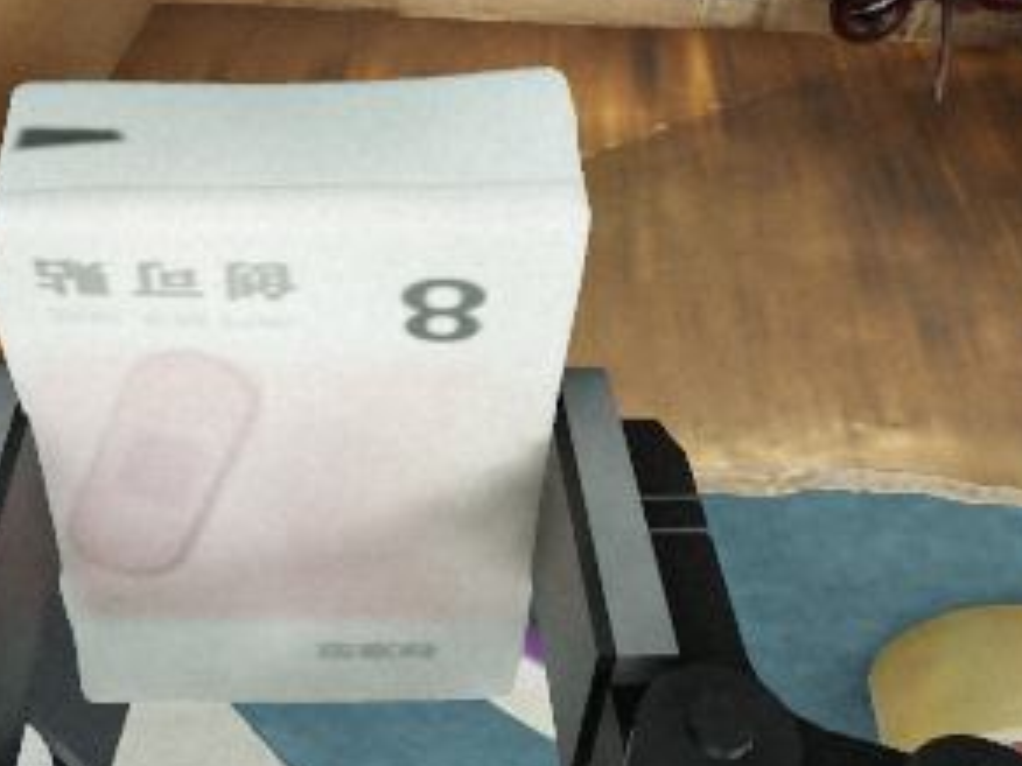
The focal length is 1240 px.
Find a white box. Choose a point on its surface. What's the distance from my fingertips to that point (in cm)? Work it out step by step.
Where the fingertips would meet: at (294, 451), depth ~ 13.2 cm
White box: at (243, 477), depth ~ 12.4 cm
Ahead = object depth - fingertip depth = 12.4 - 13.2 = -0.8 cm
Right of the fingertips ~ -0.5 cm
Down from the fingertips ~ 0.2 cm
Straight-line distance = sqrt(ahead**2 + right**2 + down**2) = sqrt((-0.8)**2 + (-0.5)**2 + 0.2**2) = 1.0 cm
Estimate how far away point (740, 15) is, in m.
0.312
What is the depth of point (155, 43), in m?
0.313
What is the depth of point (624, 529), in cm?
10.9
